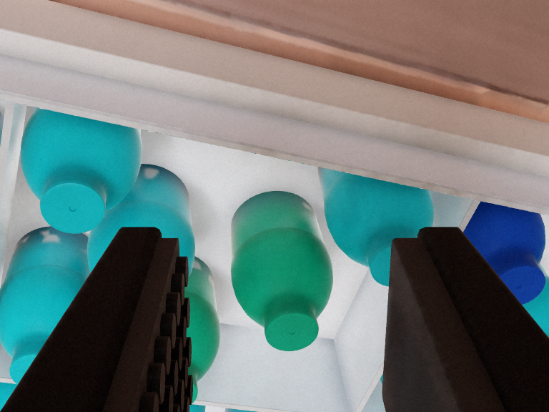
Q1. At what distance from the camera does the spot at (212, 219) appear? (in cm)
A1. 20.7 cm

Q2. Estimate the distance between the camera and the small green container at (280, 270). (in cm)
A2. 18.0 cm

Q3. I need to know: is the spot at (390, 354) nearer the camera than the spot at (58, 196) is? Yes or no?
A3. yes

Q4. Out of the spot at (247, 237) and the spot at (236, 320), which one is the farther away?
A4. the spot at (236, 320)

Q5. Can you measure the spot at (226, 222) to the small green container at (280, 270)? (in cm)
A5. 3.3 cm

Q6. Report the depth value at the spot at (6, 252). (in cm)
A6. 20.6 cm

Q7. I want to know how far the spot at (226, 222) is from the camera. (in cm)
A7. 20.8 cm

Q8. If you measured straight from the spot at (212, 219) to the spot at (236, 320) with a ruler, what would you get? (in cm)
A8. 3.9 cm

